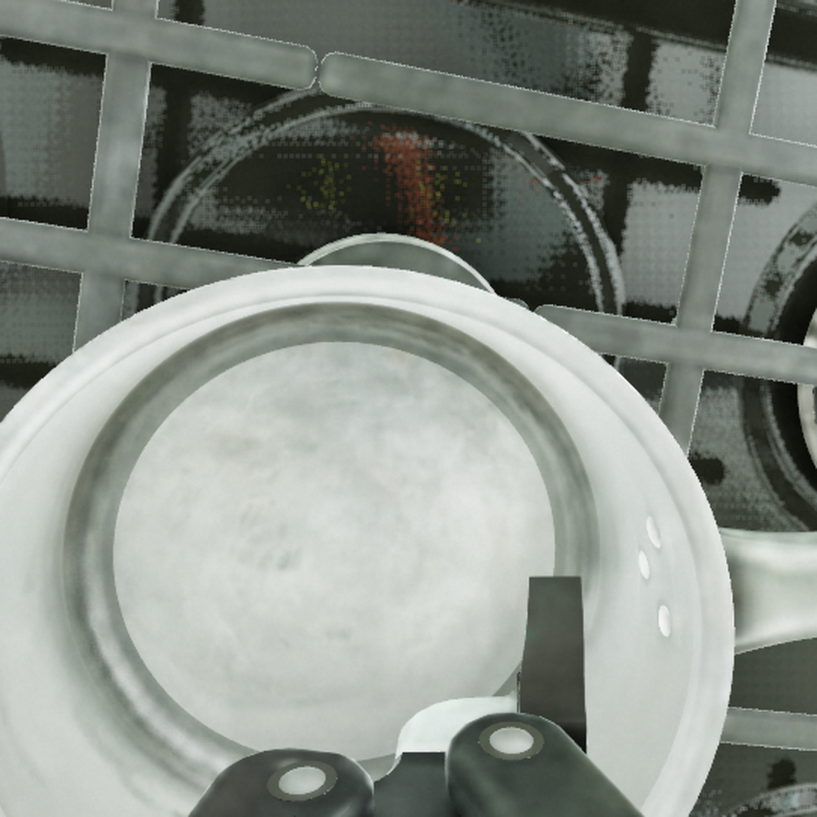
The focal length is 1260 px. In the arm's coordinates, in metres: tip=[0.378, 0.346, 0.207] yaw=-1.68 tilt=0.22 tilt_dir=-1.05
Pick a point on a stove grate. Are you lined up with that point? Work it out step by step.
Stove grate: pixel (97, 249)
Where the gripper would land: (604, 451)
Offset right in the picture ≈ -0.114 m
Offset up in the picture ≈ 0.044 m
Picture right, in the arm's axes = (cos(yaw), sin(yaw)) = (cos(-1.68), sin(-1.68)) = (-0.109, -0.994)
Picture up, in the arm's axes = (-sin(yaw), cos(yaw)) = (0.994, -0.109)
Move = offset right × picture right + offset up × picture up = -0.114 × (-0.109, -0.994) + 0.044 × (0.994, -0.109) = (0.056, 0.109) m
New position = tip + move = (0.378, 0.346) + (0.056, 0.109) = (0.434, 0.455) m
Length of the move = √(0.056² + 0.109²) = 0.123 m
Lined up (within 0.02 m)? 0.123 ≥ 0.02, so no
